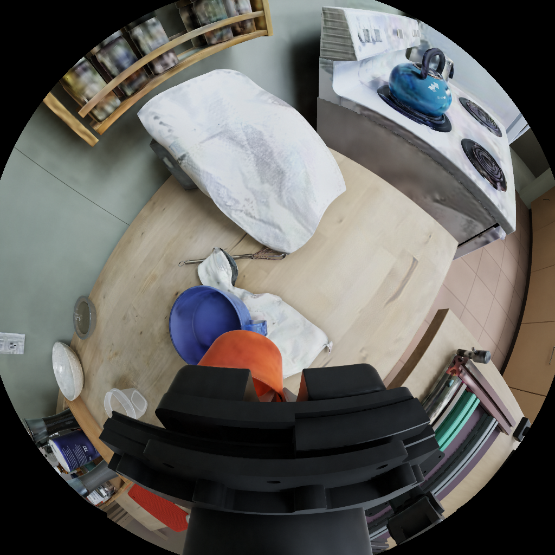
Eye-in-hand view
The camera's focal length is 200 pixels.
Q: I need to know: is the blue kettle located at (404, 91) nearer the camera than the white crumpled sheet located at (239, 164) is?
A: Nope
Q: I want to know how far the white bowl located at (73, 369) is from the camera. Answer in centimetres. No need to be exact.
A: Roughly 25cm
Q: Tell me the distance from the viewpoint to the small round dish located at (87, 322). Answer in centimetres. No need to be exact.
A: Roughly 30cm
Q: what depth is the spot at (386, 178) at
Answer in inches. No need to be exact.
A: Roughly 20in
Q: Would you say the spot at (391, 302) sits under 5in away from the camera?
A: Nope
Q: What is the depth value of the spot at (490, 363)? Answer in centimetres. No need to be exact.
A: Roughly 24cm
